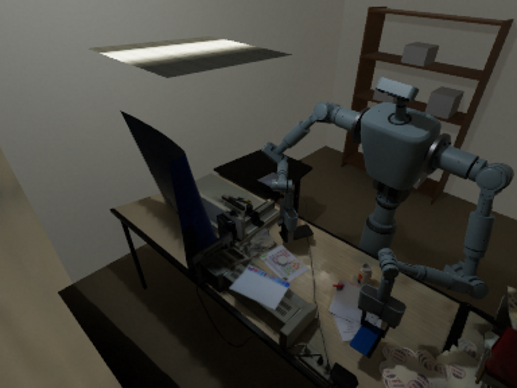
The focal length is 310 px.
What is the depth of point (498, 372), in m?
0.907
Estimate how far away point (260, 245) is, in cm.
160.6
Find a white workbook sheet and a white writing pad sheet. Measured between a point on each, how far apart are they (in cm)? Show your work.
White workbook sheet: at (292, 274), depth ≈ 149.2 cm
White writing pad sheet: at (267, 294), depth ≈ 125.9 cm
Gap across the image ≈ 11.2 cm
Depth gap = 149.2 - 125.9 = 23.3 cm
Distance = sqrt(gap across the image^2 + depth gap^2) = sqrt(11.2^2 + 23.3^2) = 25.9 cm
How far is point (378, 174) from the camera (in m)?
1.373
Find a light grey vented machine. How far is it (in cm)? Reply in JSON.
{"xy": [233, 264], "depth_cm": 138.2}
